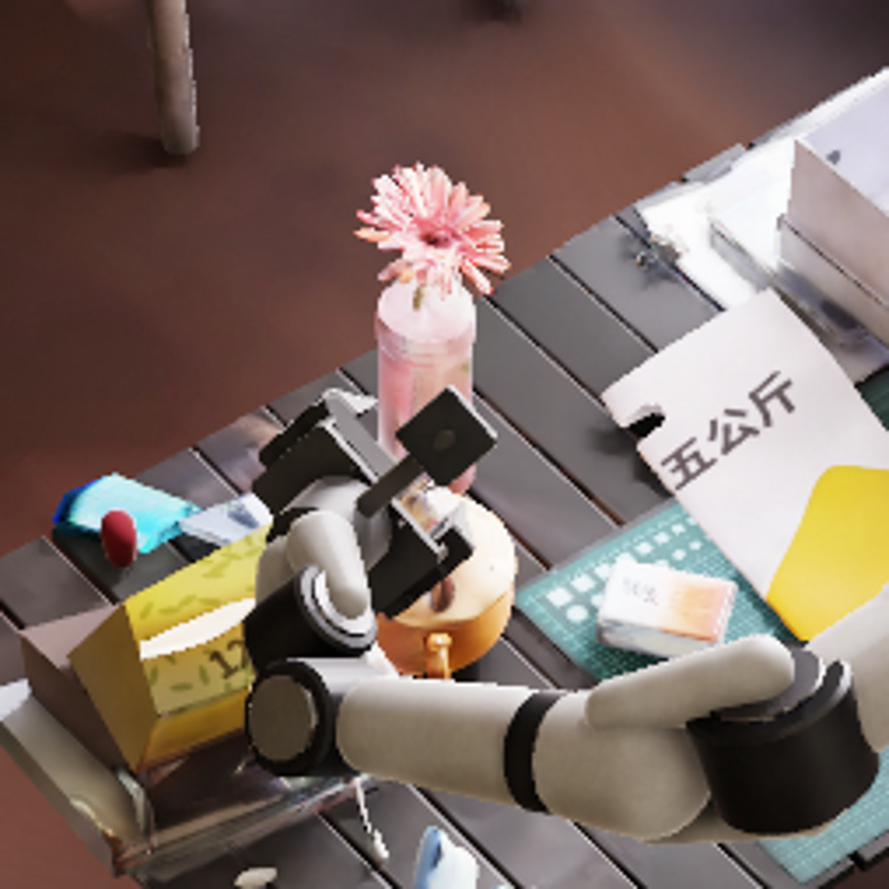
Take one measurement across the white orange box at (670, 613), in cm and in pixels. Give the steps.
Actual size ≈ 8.1 cm
Opposite edges: (602, 600), (727, 625)
Size in the image = √((727 - 602)² + (625 - 600)²) = 127 px
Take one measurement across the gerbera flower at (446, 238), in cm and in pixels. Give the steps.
Actual size ≈ 9.1 cm
Opposite edges: (373, 210), (506, 261)
Size in the image = √((506 - 373)² + (261 - 210)²) = 142 px
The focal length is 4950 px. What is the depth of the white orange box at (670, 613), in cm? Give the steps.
Depth = focal length · actual size / size in the image = 4950 · 8.1 / 127 = 315.7 cm
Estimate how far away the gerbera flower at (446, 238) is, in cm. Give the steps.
Depth = focal length · actual size / size in the image = 4950 · 9.1 / 142 = 317.2 cm
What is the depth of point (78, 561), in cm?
316.7
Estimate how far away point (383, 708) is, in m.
2.582
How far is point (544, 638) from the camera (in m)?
3.137
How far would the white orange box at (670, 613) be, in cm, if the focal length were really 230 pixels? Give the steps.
Depth = focal length · actual size / size in the image = 230 · 8.1 / 127 = 14.7 cm
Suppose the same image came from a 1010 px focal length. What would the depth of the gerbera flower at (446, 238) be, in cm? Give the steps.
Depth = focal length · actual size / size in the image = 1010 · 9.1 / 142 = 64.7 cm
